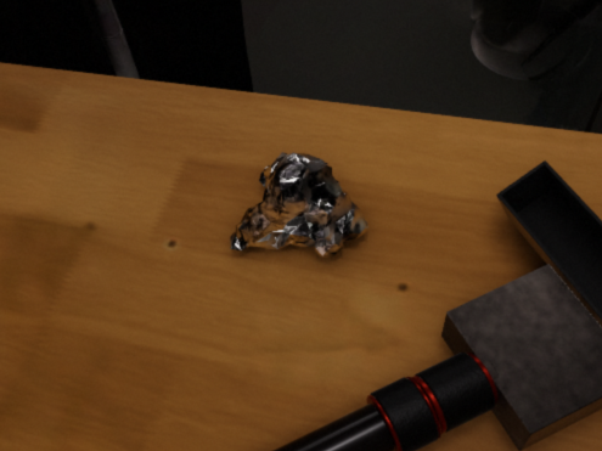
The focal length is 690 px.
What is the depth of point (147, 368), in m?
0.427
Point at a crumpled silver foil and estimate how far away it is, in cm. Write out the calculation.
Location: (276, 213)
Edges: (298, 245), (302, 153)
Size in pixels = sqrt((302 - 298)^2 + (245 - 153)^2) = 92 px
Real size ≈ 6.1 cm
Distance from the camera = focal length * real size / size in pixels = 690 * 6.1 / 92 = 45.8 cm
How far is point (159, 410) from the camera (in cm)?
41.1
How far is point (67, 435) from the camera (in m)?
0.410
